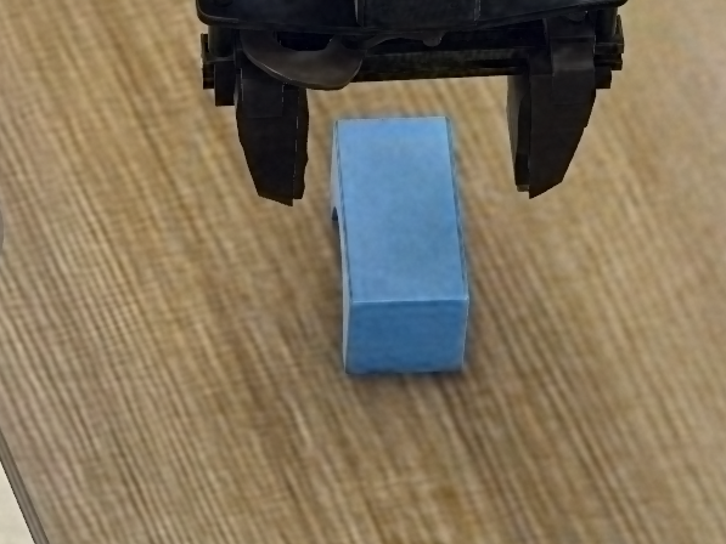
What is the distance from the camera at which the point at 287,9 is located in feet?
3.614

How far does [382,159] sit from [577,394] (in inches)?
3.02

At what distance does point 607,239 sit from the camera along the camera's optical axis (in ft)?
3.972

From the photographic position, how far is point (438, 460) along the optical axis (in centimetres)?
116.6

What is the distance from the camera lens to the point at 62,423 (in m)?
1.168

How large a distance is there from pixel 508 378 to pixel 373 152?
0.066 m

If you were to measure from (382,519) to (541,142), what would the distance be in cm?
10.2

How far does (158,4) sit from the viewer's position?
4.116 ft

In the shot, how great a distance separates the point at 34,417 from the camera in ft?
3.836

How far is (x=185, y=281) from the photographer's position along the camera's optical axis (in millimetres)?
1197

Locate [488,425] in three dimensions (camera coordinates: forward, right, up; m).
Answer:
(1.173, 0.031, -0.038)

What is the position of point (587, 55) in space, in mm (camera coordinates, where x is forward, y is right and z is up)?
(1114, 53, 51)

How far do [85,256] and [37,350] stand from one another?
1.27 inches

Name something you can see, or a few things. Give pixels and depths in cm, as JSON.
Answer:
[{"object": "blue arch block", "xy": [420, 239], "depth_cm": 116.9}]

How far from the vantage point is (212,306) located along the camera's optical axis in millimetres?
1193
